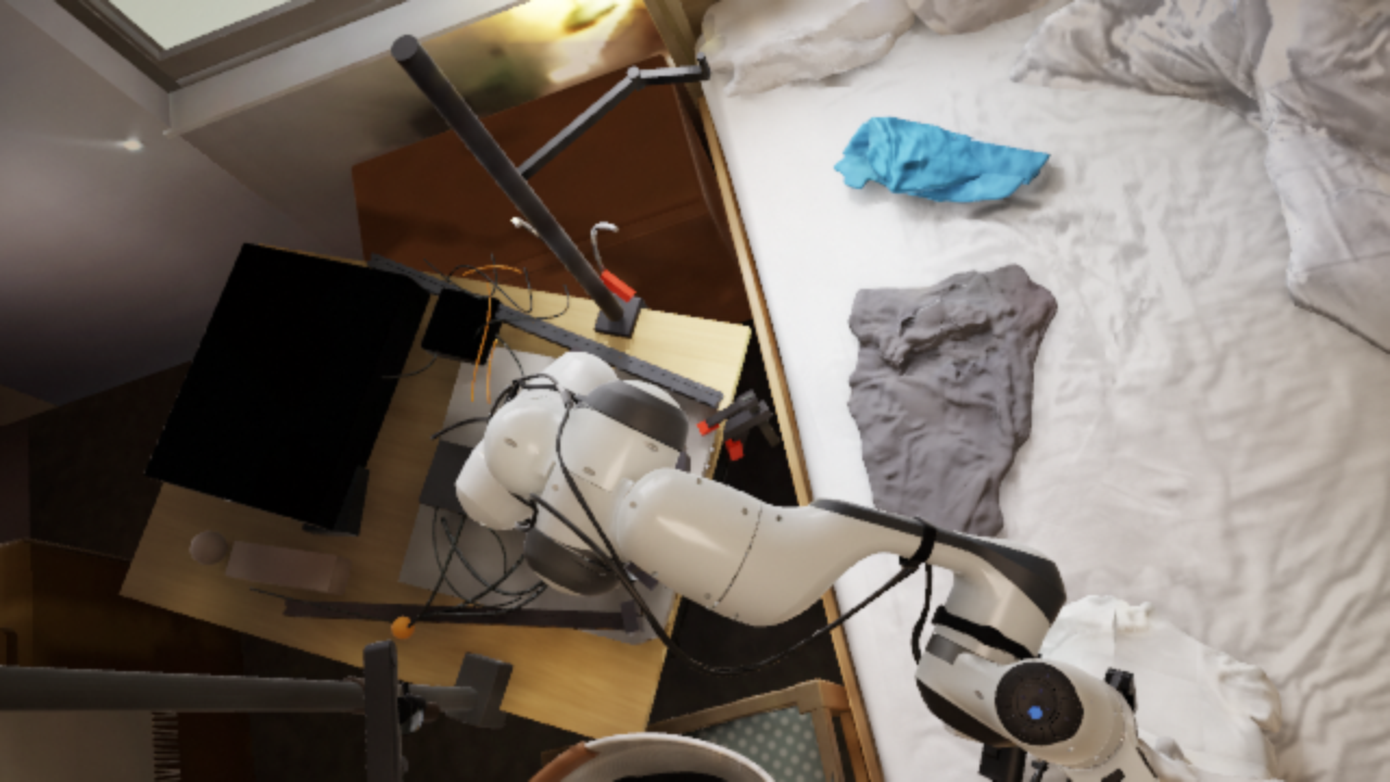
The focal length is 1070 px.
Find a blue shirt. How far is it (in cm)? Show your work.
Pixel: (887, 146)
Opposite edges: (845, 147), (1035, 178)
Size in the image = √((1035 − 845)² + (178 − 147)²) = 193 px
Physical size ≈ 32.4 cm
Depth = focal length × physical size / size in the image = 1070 × 32.4 / 193 = 179.6 cm
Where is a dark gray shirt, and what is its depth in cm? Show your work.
Pixel: (950, 463)
Opposite edges: (853, 369), (1031, 407)
Size in the image = √((1031 − 853)² + (407 − 369)²) = 182 px
Physical size ≈ 28.8 cm
Depth = focal length × physical size / size in the image = 1070 × 28.8 / 182 = 169.3 cm
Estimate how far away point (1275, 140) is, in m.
1.670
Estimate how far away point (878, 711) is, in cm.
162.0
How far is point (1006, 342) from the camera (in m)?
1.720
